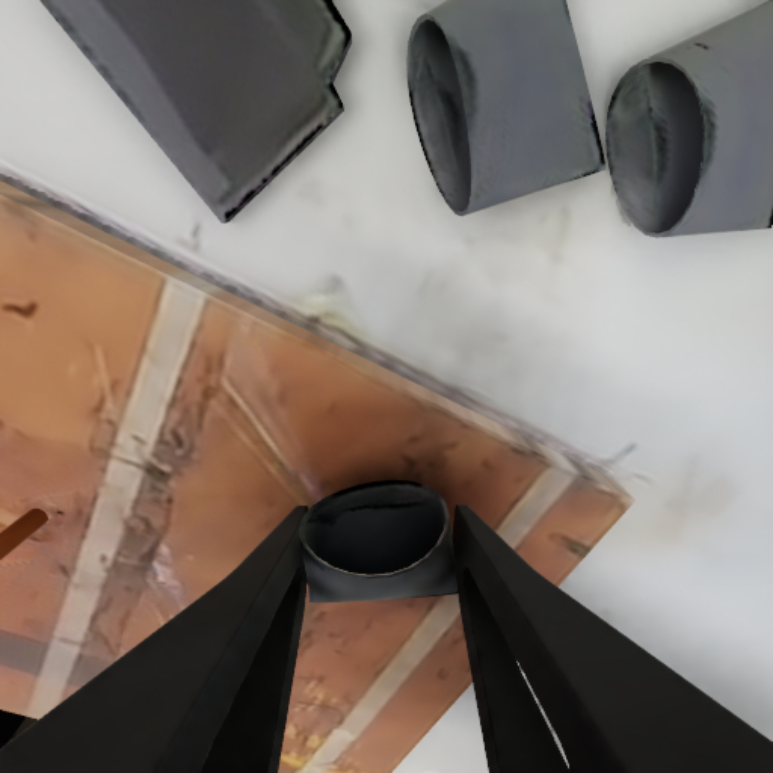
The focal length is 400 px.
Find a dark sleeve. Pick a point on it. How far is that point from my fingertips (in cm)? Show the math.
Where the fingertips would meet: at (382, 523), depth ≈ 10.7 cm
Dark sleeve: at (346, 556), depth ≈ 10.7 cm
Forward = object depth − fingertip depth = 10.7 − 10.7 = 0.0 cm
Right of the fingertips ≈ -1.0 cm
Down from the fingertips ≈ 0.9 cm
Distance = √(forward² + right² + down²) = √(0.0² + (-1.0)² + 0.9²) = 1.3 cm
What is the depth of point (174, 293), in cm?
9.4
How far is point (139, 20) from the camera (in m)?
0.08
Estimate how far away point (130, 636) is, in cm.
13.4
